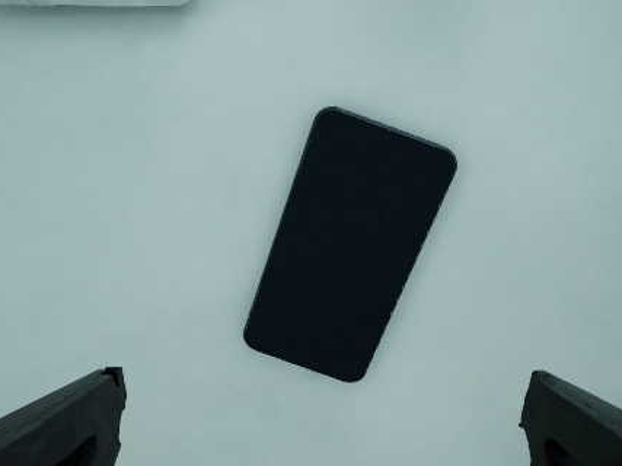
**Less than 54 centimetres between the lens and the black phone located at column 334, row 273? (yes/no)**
yes

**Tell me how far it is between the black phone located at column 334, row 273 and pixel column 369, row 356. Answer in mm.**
57

